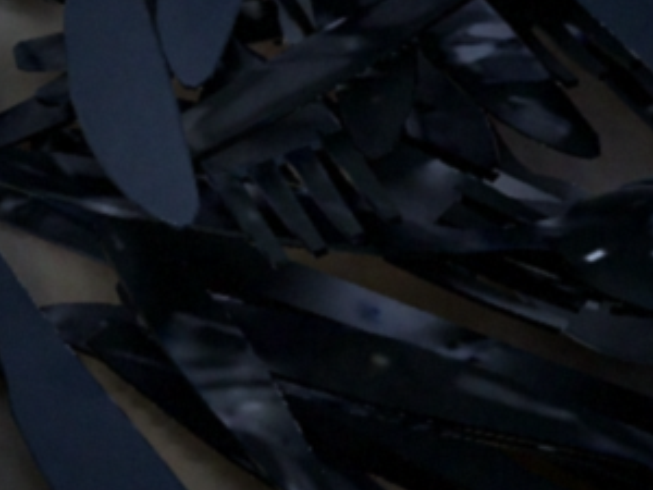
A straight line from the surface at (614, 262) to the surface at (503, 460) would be 4 centimetres long.
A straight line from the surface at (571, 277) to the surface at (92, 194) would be 9 centimetres long.
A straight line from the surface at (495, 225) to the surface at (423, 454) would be 4 centimetres long.
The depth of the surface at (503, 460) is 24 centimetres.
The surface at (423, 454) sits 24 centimetres from the camera.
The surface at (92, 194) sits 23 centimetres from the camera.
